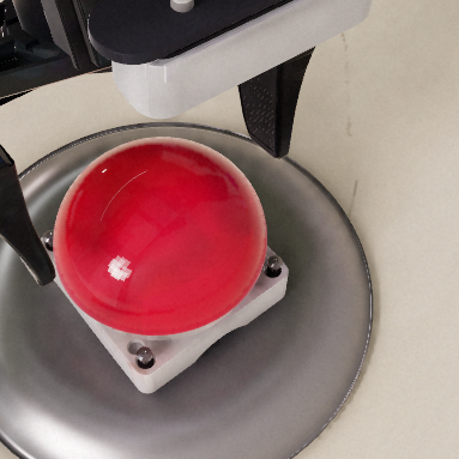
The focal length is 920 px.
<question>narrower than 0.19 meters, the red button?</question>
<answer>yes</answer>
